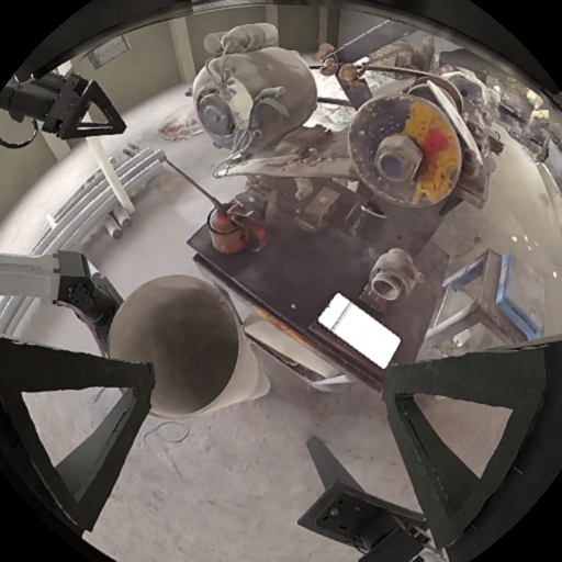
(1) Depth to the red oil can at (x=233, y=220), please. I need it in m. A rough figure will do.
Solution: 0.39 m
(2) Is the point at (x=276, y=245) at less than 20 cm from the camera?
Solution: No
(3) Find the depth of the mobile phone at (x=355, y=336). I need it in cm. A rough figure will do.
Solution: 40 cm
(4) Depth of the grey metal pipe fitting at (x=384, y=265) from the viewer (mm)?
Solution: 344 mm
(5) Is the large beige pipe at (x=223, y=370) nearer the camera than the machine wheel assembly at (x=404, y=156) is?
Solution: No
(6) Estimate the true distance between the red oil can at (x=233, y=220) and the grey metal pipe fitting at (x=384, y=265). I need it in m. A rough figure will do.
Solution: 0.26 m
